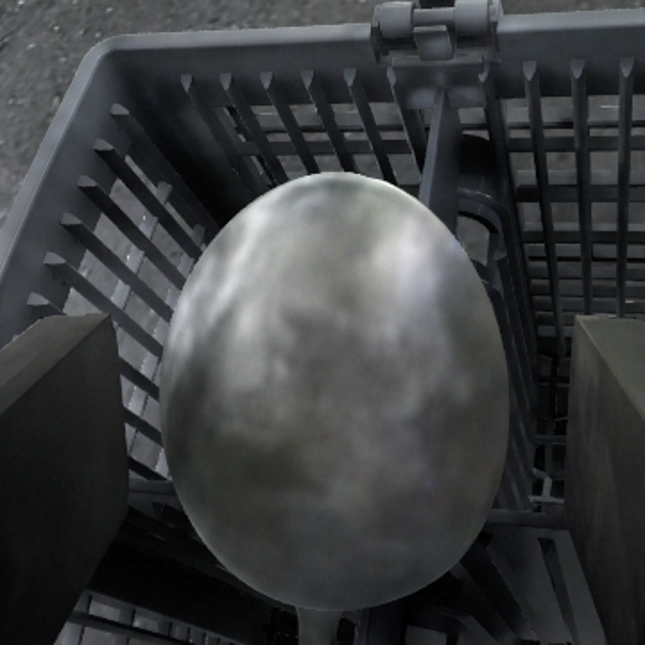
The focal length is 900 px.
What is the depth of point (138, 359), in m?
0.265
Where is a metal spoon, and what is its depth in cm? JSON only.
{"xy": [321, 482], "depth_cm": 8.7}
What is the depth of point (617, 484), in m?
0.072
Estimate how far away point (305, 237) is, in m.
0.084
